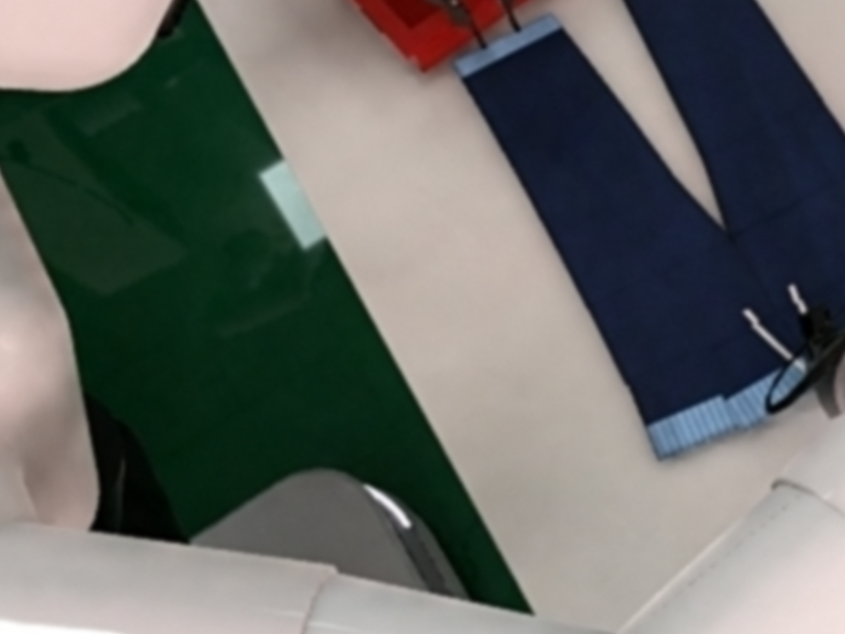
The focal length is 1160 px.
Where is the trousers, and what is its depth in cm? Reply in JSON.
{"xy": [726, 346], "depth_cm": 100.2}
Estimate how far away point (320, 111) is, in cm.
118.4
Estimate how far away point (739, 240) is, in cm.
105.1
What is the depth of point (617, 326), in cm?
102.6
